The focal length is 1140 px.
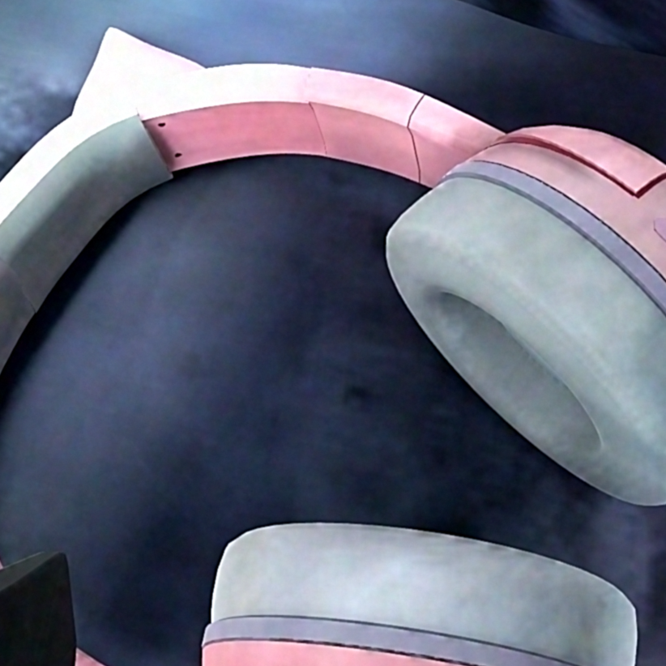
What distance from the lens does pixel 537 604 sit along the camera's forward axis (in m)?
0.21

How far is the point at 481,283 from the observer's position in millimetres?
239

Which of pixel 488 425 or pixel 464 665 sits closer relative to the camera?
pixel 464 665

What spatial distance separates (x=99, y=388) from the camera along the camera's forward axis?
0.31 metres

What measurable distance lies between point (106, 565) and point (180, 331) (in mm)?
66

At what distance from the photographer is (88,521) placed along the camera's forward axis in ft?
0.99

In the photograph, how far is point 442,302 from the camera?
0.28 metres

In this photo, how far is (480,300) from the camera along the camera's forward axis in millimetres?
243

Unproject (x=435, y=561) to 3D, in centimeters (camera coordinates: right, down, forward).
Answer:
(1.9, 4.2, 21.1)

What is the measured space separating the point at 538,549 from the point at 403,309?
0.07 m

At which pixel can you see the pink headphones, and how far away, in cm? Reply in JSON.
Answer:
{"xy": [570, 219], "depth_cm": 23.3}

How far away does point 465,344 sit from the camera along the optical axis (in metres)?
0.29

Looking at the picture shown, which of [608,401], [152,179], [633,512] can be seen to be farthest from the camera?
[152,179]

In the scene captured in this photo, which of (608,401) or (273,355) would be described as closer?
(608,401)

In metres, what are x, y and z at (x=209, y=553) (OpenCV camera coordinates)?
(-0.032, 0.057, 0.298)

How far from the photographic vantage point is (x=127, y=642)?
0.29 metres

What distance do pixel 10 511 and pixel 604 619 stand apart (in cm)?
16.0

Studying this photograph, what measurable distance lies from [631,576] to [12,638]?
0.701ft
